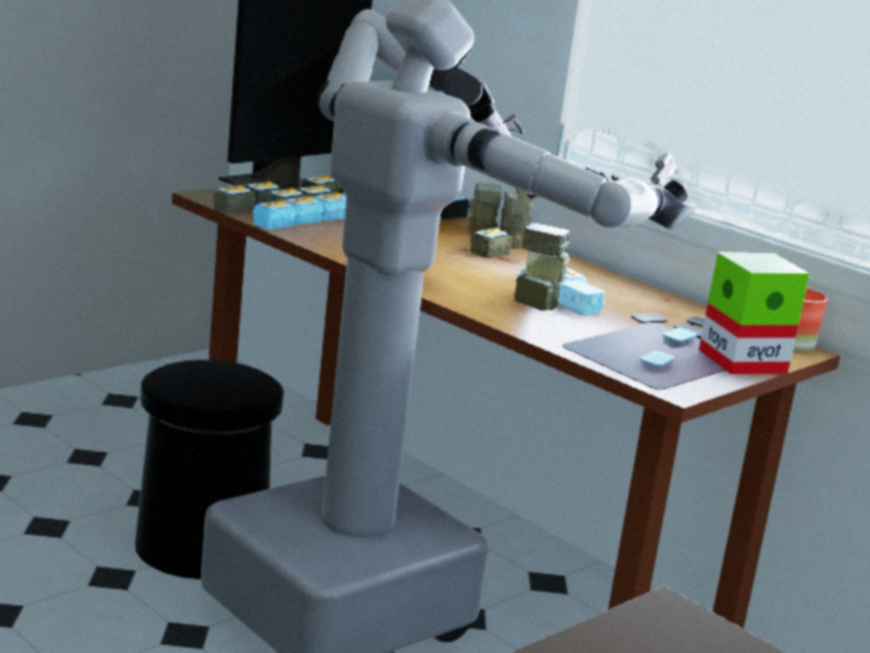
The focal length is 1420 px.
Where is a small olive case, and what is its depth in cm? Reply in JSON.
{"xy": [534, 234], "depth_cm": 320.9}
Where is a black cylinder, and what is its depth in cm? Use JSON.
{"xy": [223, 456], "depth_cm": 338.9}
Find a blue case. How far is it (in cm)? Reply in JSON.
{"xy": [307, 206], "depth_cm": 370.5}
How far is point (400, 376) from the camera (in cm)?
309.4
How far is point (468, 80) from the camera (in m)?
3.202
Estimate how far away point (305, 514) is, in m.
3.275
